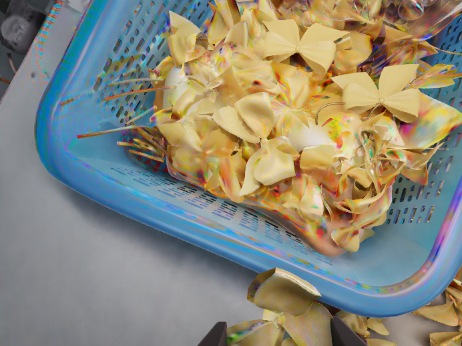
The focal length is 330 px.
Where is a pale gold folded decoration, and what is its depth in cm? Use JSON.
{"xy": [286, 305], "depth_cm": 10.4}
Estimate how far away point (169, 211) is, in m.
0.145
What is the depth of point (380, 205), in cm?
15.9
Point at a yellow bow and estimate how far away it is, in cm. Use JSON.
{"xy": [280, 39], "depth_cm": 16.9}
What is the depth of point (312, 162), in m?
0.153
